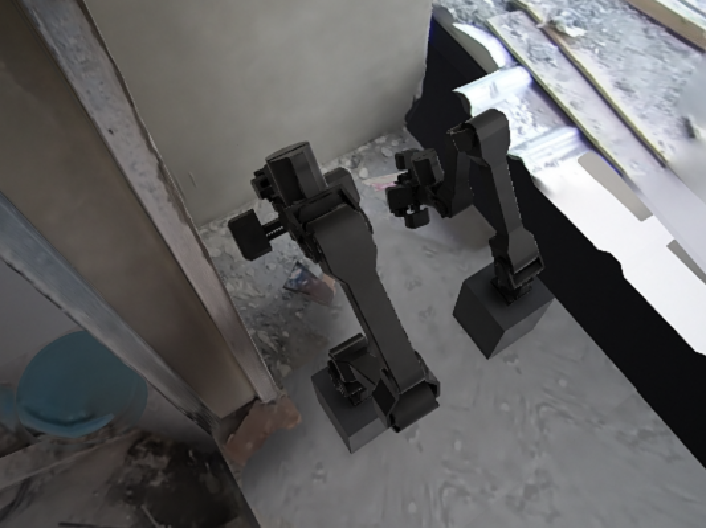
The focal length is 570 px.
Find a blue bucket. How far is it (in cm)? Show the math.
Position in the image: (98, 380)
Opposite edges: (30, 360), (120, 433)
Size in the image = √((120 − 30)² + (433 − 360)²) = 116 px
Physical size ≈ 29.1 cm
Distance from the camera = focal length × physical size / size in the image = 570 × 29.1 / 116 = 143.0 cm
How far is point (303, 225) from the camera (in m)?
0.690
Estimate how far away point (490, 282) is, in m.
1.199
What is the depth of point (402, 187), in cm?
129.5
